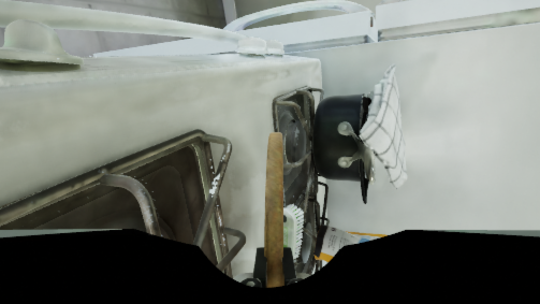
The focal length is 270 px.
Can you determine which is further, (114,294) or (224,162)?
(224,162)

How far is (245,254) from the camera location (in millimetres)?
349

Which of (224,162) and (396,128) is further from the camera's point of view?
(396,128)

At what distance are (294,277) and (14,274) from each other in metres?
0.15

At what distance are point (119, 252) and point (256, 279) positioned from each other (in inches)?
5.47

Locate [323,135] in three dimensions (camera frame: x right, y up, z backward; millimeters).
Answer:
(92, 27, -462)

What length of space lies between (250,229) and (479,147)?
557 millimetres

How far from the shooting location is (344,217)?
0.79m

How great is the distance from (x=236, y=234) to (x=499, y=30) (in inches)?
24.73

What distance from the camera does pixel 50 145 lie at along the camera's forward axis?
14.1 centimetres

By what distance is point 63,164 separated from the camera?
0.15 meters

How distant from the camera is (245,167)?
0.34 m

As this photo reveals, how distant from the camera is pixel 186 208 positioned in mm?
270

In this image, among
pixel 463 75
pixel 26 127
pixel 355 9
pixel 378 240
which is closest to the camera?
pixel 378 240

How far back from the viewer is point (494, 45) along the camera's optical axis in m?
0.54

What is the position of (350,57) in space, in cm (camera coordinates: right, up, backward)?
(19.1, 22.4, -64.3)

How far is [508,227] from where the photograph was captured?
2.069 feet

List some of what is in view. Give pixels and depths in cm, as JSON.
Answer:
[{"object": "black pan", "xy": [347, 150], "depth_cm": 45.0}, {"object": "burner knob", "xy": [40, 51], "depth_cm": 17.0}, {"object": "brown round wooden board", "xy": [273, 258], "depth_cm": 16.7}, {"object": "checked white towel", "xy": [385, 130], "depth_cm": 40.7}, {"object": "grate", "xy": [151, 217], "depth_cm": 15.7}, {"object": "oven door handle", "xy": [103, 22], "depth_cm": 29.6}]
